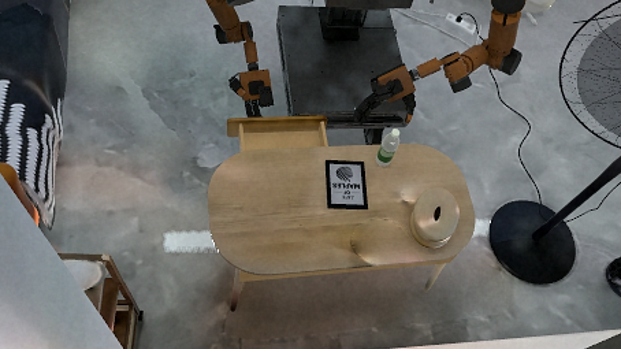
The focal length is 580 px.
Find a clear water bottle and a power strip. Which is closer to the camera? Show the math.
Clear water bottle: pixel (391, 147), depth ≈ 216.5 cm
Power strip: pixel (456, 23), depth ≈ 336.8 cm
Comparison: 216.5 < 336.8
Answer: clear water bottle
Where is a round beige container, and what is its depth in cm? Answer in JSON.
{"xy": [424, 242], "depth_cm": 213.6}
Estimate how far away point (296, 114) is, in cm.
243.8
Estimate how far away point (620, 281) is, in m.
2.782
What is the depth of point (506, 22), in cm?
215.4
